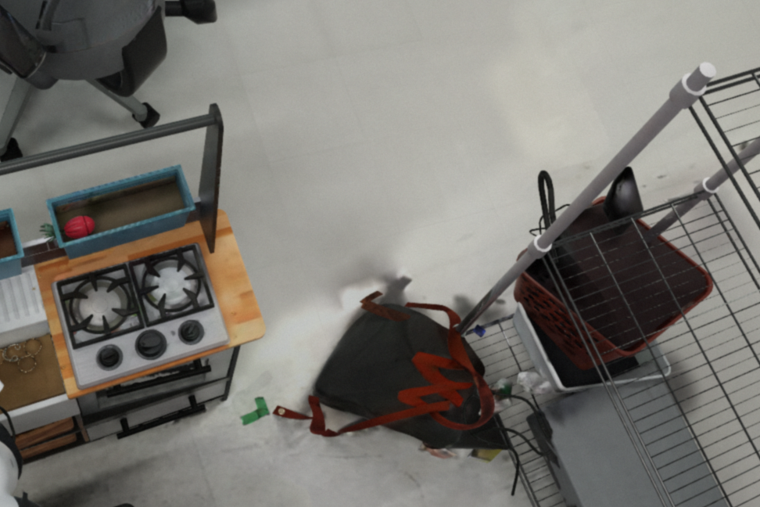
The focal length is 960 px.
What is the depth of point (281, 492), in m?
2.355
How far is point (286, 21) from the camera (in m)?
2.975
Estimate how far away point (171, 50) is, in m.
2.849
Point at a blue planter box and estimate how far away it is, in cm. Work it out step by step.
Location: (155, 196)
Edges: (53, 230), (189, 191)
Span in the image = sqrt((189 - 53)^2 + (230 - 191)^2) = 141 px
True span ≈ 25.9 cm
Depth = focal length * true span / span in the image = 960 * 25.9 / 141 = 176.3 cm
